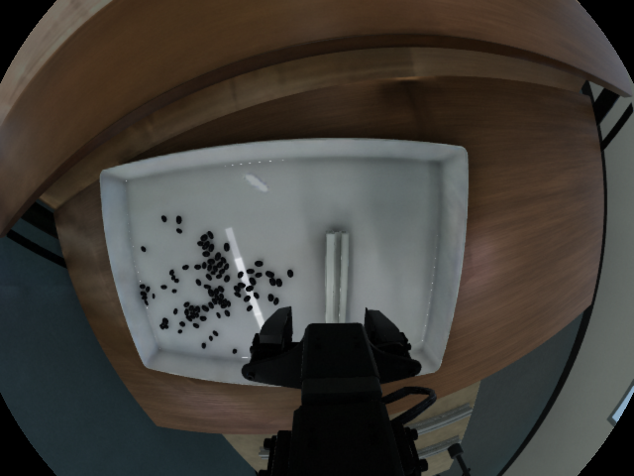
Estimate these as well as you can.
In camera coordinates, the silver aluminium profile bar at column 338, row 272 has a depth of 0.224 m.
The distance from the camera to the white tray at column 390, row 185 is 0.227 m.
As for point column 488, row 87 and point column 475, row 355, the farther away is point column 475, row 355.
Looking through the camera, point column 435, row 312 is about 0.247 m away.
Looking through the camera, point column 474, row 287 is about 0.255 m away.
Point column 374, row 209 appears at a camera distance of 0.231 m.
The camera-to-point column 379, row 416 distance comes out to 0.056 m.
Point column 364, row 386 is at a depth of 0.071 m.
